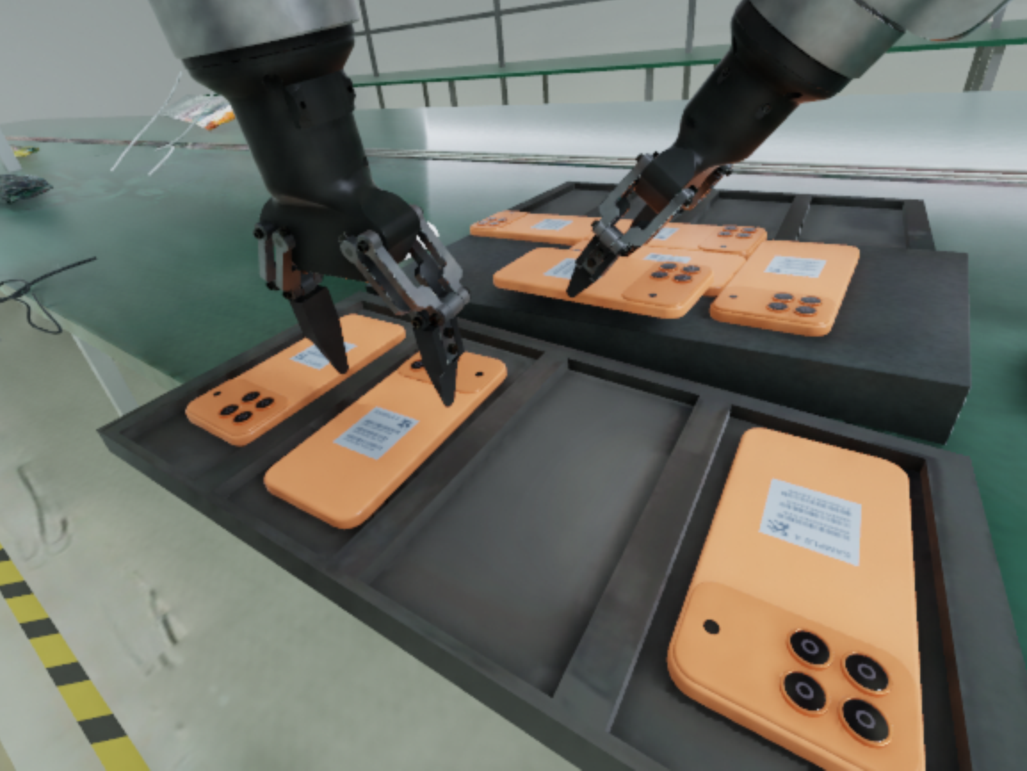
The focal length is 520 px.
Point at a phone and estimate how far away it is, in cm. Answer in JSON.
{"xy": [614, 292], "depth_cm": 37.4}
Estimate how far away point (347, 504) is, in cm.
27.3
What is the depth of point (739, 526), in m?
0.239
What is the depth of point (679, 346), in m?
0.364
